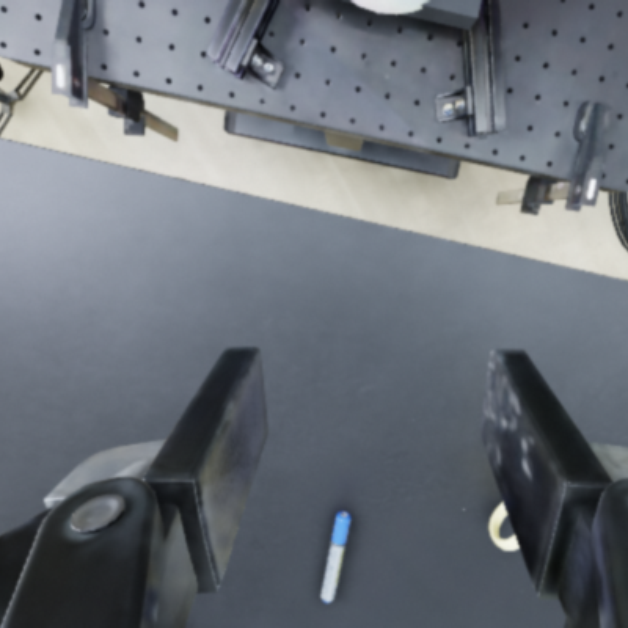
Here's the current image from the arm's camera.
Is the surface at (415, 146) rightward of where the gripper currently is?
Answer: yes
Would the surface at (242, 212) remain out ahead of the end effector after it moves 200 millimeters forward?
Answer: yes
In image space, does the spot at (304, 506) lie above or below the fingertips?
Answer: below
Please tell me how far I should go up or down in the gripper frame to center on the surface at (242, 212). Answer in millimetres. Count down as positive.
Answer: 42
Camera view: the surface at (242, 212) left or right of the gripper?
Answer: left
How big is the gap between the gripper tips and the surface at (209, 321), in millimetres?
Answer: 440
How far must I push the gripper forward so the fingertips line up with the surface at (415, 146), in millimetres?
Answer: 419
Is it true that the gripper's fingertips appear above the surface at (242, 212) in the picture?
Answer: no
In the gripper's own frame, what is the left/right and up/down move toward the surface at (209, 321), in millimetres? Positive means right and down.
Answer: (-177, 156)
